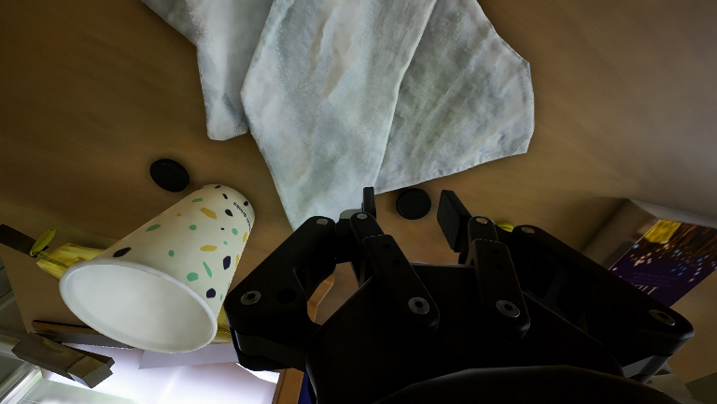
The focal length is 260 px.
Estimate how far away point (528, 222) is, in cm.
24.8
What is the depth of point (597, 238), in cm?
24.9
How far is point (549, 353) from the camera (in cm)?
6.9
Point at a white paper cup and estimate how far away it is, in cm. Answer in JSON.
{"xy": [199, 243], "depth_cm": 17.6}
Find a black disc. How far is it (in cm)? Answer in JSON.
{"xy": [176, 182], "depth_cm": 23.6}
